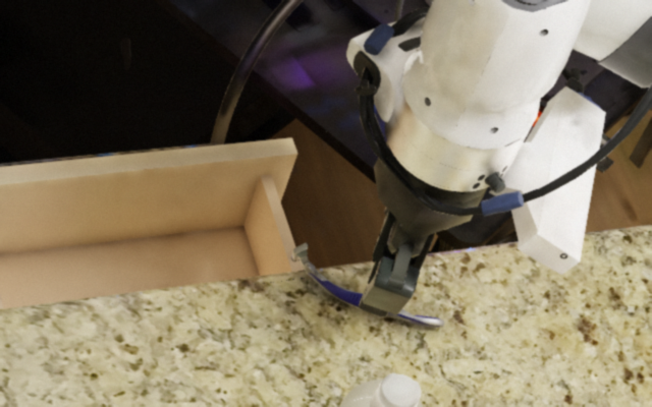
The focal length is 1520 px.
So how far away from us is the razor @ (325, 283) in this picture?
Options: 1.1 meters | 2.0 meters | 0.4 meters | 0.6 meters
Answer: 1.1 meters
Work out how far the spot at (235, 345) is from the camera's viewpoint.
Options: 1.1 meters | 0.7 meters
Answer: 1.1 meters
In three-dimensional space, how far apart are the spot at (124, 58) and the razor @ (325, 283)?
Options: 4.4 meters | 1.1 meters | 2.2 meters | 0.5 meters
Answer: 1.1 meters
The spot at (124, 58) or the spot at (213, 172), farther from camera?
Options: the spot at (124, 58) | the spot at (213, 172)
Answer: the spot at (124, 58)
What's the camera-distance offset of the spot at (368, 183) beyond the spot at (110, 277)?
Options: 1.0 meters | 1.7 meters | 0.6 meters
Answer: 1.0 meters
